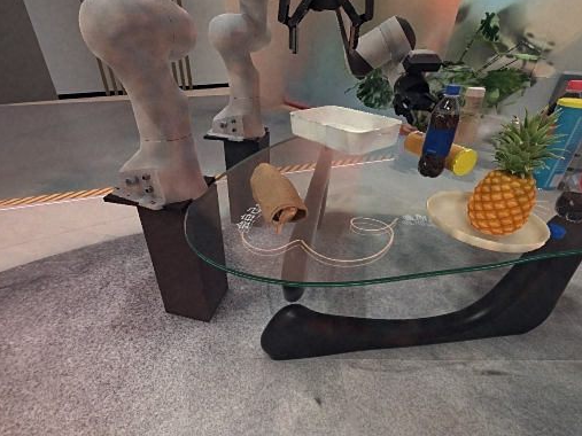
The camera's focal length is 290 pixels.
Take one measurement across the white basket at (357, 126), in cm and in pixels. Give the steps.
Physical size ≈ 37.8 cm
Opposite edges: (290, 118), (396, 141)
Size in the image = √((396 - 290)² + (141 - 118)²) = 108 px
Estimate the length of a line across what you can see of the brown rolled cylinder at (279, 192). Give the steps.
Physical size ≈ 8.6 cm
Opposite edges: (258, 205), (293, 185)
Size in the image = √((293 - 258)² + (205 - 185)²) = 40 px
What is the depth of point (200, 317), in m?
0.822
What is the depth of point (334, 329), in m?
0.699
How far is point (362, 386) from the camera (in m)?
0.677
